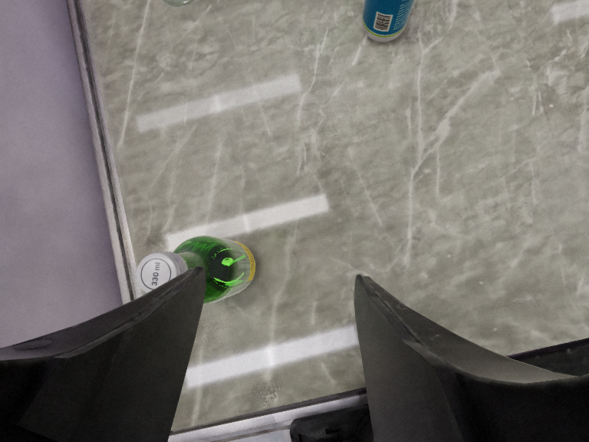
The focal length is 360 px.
**Relative to my fingertips, how far to the side is the point at (46, 74)? [inches] No need to be exact.**
left: 11 inches

**Estimate how far the point at (149, 72) sits to the left or right of the gripper tips. [inches] No need to be exact.**
left: 7 inches

**The point at (266, 374) sits on which side of the fingers, left or right?**
left

**The point at (46, 74) — how far ahead of the fingertips along the approach axis? [inches] No need to be exact.**
13 inches

**How far forward must the end effector still travel before its fingertips draw level with the point at (149, 72)? [inches] No need to be exact.**
14 inches

